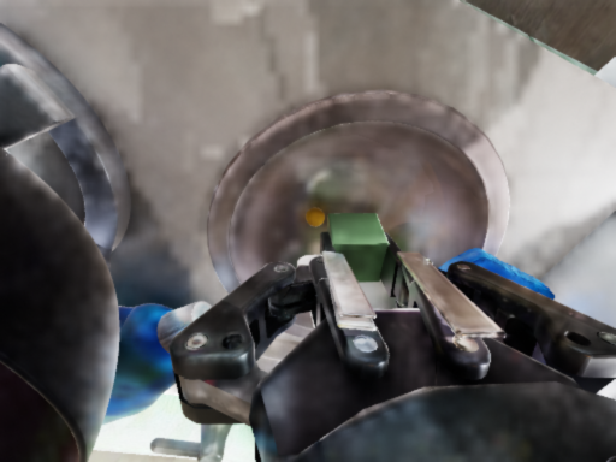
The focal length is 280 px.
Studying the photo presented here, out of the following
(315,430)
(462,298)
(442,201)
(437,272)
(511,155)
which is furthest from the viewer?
(442,201)

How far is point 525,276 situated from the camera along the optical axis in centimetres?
15.9

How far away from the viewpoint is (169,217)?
14.5cm

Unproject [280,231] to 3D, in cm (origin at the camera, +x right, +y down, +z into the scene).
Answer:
(-2.0, 0.0, 21.0)

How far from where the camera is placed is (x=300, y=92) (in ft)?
0.379

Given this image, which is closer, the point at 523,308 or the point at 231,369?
the point at 231,369

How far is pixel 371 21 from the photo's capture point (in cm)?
10.4

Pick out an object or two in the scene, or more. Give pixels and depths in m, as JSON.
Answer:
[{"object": "green cube", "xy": [368, 256], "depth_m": 0.152}]

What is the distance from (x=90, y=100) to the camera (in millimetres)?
114

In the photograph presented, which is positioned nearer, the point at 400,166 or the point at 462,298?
the point at 462,298

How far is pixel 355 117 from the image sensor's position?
120 mm

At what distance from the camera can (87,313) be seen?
0.256ft

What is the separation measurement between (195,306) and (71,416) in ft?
0.285

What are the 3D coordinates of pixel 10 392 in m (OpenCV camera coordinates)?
(-0.140, 0.076, 0.134)

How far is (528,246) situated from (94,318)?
0.209m

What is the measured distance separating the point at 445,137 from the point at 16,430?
23.0cm

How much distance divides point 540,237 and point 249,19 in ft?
0.606

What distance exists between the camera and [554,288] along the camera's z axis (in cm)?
17.5
